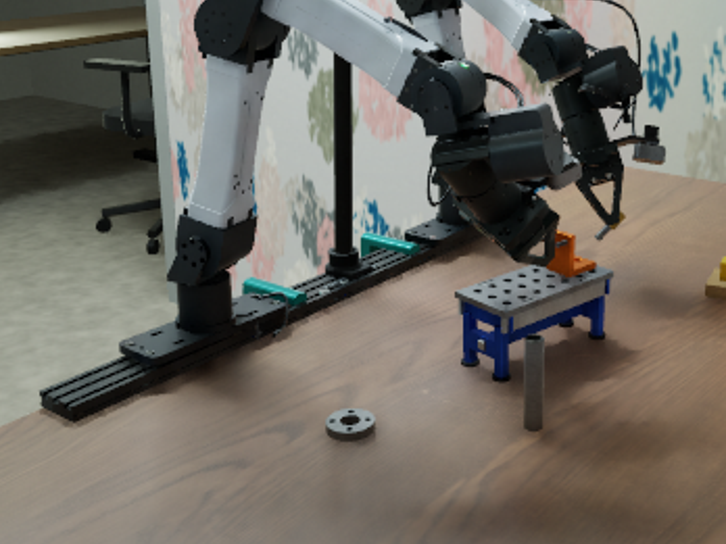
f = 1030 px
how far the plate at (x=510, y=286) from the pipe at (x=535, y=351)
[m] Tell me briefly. Just about 0.18 meters.
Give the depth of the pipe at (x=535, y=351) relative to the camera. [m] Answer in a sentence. I'd say 1.03 meters.
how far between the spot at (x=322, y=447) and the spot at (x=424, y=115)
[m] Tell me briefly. Around 0.34 meters, point to point.
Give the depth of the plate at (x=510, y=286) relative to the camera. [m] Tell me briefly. About 1.20 meters from the camera.
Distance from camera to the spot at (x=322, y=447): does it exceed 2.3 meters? no
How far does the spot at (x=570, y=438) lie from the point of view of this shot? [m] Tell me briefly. 1.05 meters from the camera.
